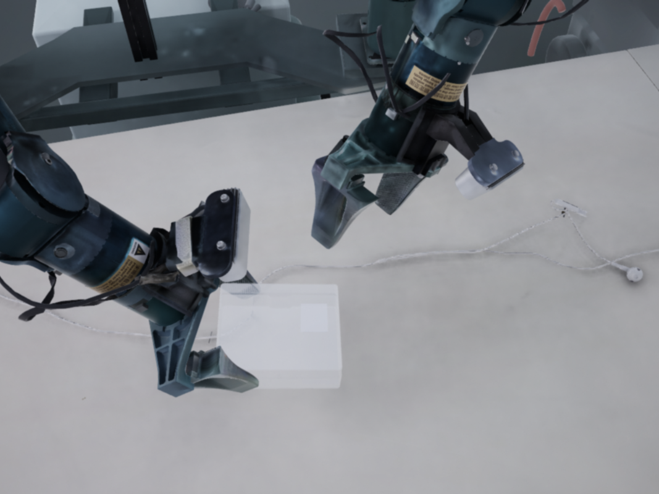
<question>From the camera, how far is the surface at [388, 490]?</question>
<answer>62.2 cm.</answer>
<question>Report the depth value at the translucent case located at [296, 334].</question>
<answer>63.4 cm.</answer>
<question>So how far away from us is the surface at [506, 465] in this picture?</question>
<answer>63.4 cm.</answer>
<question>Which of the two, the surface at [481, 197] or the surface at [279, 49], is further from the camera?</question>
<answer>The surface at [279, 49].</answer>
